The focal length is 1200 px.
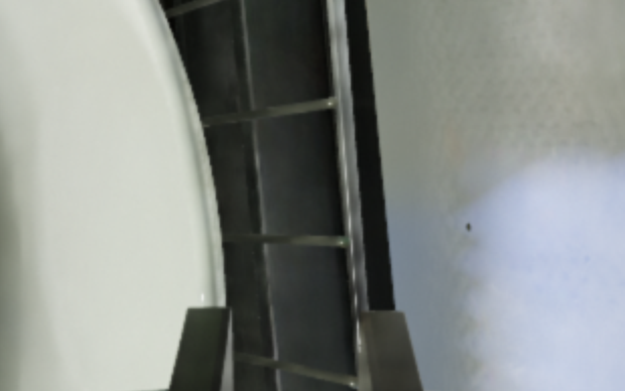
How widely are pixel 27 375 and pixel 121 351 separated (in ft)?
0.205

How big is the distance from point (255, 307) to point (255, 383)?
25 millimetres

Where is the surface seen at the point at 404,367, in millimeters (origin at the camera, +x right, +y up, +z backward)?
(13, -24, -164)

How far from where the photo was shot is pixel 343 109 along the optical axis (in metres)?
0.204

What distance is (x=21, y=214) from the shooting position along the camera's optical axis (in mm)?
332

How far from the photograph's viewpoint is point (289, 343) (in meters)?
0.315

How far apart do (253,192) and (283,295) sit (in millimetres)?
28

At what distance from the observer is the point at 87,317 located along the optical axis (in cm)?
29.4

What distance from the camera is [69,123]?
295mm

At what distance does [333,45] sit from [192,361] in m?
0.066

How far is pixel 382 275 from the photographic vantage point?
0.961 ft

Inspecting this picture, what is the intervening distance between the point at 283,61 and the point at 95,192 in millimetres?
64

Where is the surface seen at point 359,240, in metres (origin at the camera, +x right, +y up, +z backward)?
(0.008, -0.008, -0.206)

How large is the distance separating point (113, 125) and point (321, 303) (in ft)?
0.260

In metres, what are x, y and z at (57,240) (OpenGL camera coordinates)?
(-0.065, -0.012, -0.308)

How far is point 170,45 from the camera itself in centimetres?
21.4

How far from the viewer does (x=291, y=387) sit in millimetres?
315

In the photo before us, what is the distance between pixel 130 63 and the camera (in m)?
0.265
